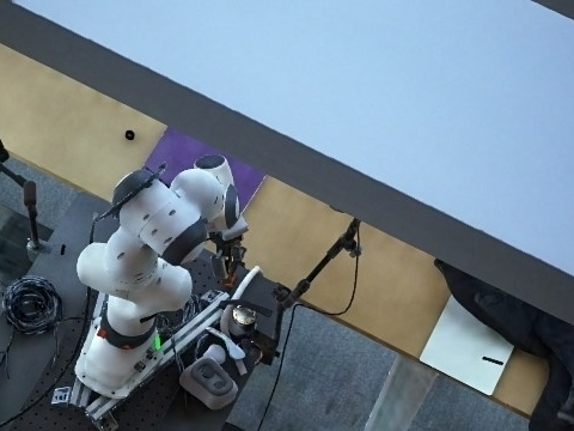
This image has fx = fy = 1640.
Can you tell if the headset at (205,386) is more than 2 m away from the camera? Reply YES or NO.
YES.
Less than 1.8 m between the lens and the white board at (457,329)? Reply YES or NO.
NO.
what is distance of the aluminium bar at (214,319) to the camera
3.95 m.
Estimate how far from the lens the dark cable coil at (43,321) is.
3.93 m.
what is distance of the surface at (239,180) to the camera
4.31 m.
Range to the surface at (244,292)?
4.05 m.
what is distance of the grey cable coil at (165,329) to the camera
3.93 m.
